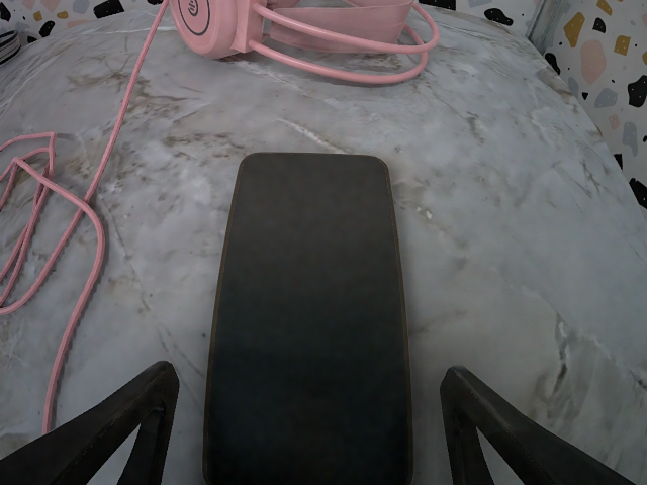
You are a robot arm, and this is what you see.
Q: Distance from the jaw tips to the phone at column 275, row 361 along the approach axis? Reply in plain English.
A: 0.5 in ahead.
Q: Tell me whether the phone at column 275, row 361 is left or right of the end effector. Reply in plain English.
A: Left, judging by the image.
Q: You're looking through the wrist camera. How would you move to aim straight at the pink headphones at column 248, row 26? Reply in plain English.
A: Shift it 1.7 in to the left and 5.0 in up.
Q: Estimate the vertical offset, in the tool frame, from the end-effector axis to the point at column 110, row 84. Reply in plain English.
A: Moving 4.2 in up aligns it.
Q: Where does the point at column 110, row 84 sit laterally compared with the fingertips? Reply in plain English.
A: Something like 7.0 in to the left.
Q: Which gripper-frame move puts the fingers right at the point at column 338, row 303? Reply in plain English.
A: Roughly 0.4 in to the right, 0.2 in up and 1.3 in forward.
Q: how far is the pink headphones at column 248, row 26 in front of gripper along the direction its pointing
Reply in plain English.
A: Roughly 6.2 in.
